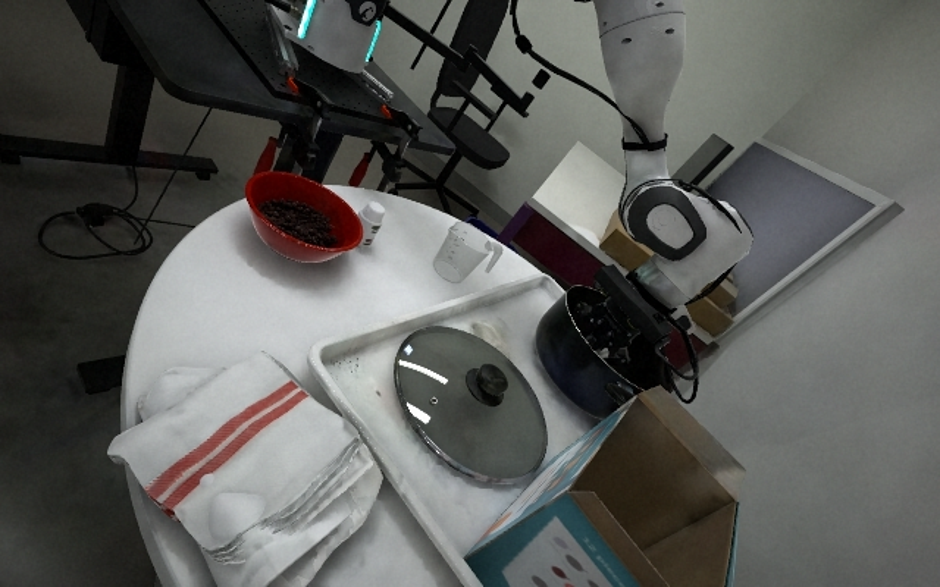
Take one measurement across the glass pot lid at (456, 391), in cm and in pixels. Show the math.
True size ≈ 24.0 cm
Opposite edges: (405, 340), (535, 470)
Apparent size = √((535 − 405)² + (470 − 340)²) = 184 px
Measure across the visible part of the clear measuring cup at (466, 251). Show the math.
True size ≈ 11.2 cm
Opposite edges: (446, 281), (481, 232)
Apparent size = √((481 − 446)² + (281 − 232)²) = 60 px
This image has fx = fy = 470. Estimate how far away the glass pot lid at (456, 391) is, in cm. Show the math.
Depth = focal length × true size ÷ apparent size = 470 × 24.0 ÷ 184 = 61.3 cm
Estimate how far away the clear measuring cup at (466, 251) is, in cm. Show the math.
Depth = focal length × true size ÷ apparent size = 470 × 11.2 ÷ 60 = 87.7 cm
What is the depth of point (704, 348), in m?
1.536
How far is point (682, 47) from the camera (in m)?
0.623
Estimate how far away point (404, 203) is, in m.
0.958
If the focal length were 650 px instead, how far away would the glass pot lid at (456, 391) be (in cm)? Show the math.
Depth = focal length × true size ÷ apparent size = 650 × 24.0 ÷ 184 = 84.8 cm
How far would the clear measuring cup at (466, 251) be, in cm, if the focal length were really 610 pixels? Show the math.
Depth = focal length × true size ÷ apparent size = 610 × 11.2 ÷ 60 = 113.9 cm
